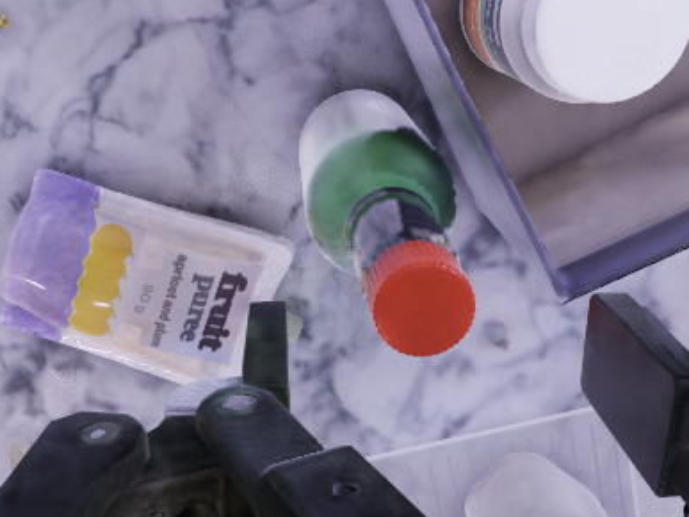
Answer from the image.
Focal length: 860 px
[request] Tell me if the green sauce bottle located at (355,166) is beyond 0.11 meters from the camera. True or false?
[reply] True.
[request] what's the gap in depth from the spot at pixel (273,503) to the spot at pixel (483,61)
Tell me briefly.
[reply] The spot at pixel (483,61) is 0.248 meters farther back.
[request] Tell me the distance from the camera to the spot at pixel (73,252). Tell me briefly.
[reply] 0.338 meters from the camera.
[request] In three-dimensional space, how far apart are the food packet located at (72,255) and the green sauce bottle located at (355,166)? Tell me briefly.
[reply] approx 0.141 meters
[request] Is it the spot at pixel (634,353) or the spot at pixel (226,361) that's farther from the camera? Tell me briefly.
[reply] The spot at pixel (226,361) is further away.
[request] The food packet located at (72,255): more than 0.23 meters from the lens or not? True or false?
[reply] True.
[request] How far back from the lens is the spot at pixel (485,120)? Tell me briefly.
[reply] The camera is 0.358 meters from the spot at pixel (485,120).
